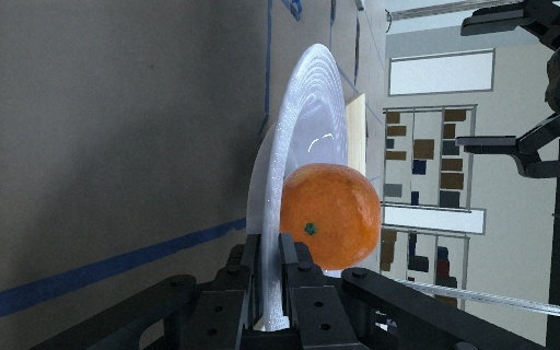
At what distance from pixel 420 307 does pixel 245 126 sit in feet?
0.73

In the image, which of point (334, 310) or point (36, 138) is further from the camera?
point (36, 138)

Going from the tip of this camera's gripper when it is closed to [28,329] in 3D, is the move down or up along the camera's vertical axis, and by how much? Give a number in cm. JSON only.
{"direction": "down", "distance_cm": 2.3}

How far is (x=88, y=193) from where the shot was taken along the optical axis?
14.7 cm

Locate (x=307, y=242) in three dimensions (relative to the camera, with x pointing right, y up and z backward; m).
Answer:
(0.017, -0.042, -0.192)

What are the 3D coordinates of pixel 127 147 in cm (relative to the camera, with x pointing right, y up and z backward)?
(-8.2, 1.5, -16.6)

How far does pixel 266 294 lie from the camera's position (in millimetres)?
121

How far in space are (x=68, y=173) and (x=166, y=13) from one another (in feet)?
0.37

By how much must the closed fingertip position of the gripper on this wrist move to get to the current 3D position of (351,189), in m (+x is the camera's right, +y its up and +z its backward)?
(0.048, 0.031, -0.039)

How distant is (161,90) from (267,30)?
0.17 metres

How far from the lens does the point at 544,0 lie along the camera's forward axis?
0.721ft

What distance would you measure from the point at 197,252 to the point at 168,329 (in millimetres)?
127

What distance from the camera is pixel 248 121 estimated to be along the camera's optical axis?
28.6 cm

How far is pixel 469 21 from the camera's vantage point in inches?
9.41

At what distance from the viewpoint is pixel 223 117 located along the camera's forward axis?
24.8 centimetres

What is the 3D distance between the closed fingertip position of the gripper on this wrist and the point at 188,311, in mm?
55

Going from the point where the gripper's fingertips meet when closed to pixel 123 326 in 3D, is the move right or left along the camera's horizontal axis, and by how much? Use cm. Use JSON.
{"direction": "left", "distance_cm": 3.6}

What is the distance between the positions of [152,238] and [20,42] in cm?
11.4

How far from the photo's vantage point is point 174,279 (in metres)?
0.10

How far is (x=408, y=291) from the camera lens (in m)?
0.09

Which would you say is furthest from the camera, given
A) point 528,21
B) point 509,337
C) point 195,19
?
point 528,21

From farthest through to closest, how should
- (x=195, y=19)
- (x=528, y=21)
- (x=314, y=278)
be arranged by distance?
(x=528, y=21) > (x=195, y=19) > (x=314, y=278)

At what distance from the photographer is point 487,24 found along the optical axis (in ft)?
0.78

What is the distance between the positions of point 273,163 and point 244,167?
0.532 ft

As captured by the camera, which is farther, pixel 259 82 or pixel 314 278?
pixel 259 82

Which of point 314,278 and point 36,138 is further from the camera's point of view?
point 36,138

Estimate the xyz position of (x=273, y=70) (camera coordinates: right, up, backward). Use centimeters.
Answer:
(-0.6, 11.2, -33.1)
